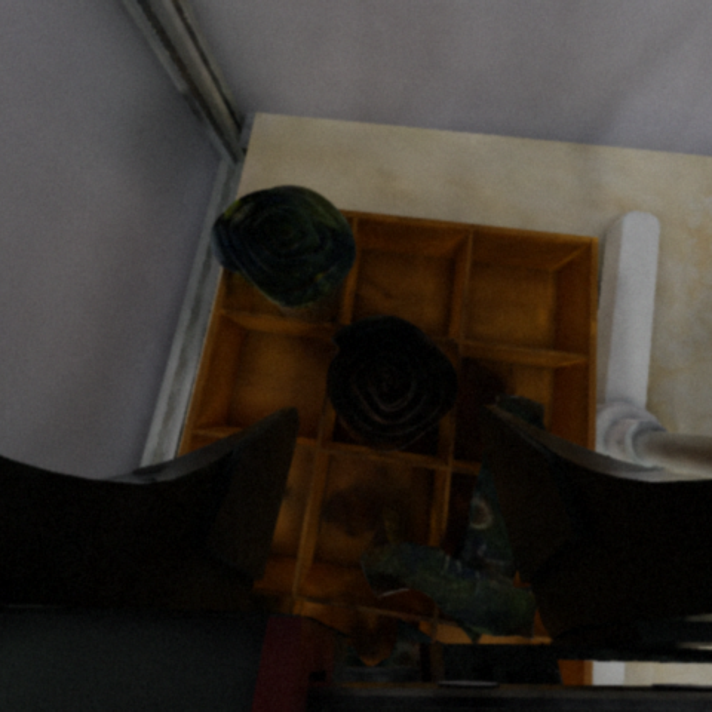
[request] Ignore everything else; how wide is the dark rolled cloth located at <364, 376> (centimeters)? No need to be exact.
[reply] ~7 centimeters
[request] Depth estimate for the dark green cloth roll located at <260, 230>, please. Report lengths in centimeters. No need to be exact.
[reply] ~20 centimeters
[request] How far off is the dark green cloth roll located at <260, 230> from the dark rolled cloth located at <364, 376> (centimeters)? No need to be exact.
[reply] ~11 centimeters
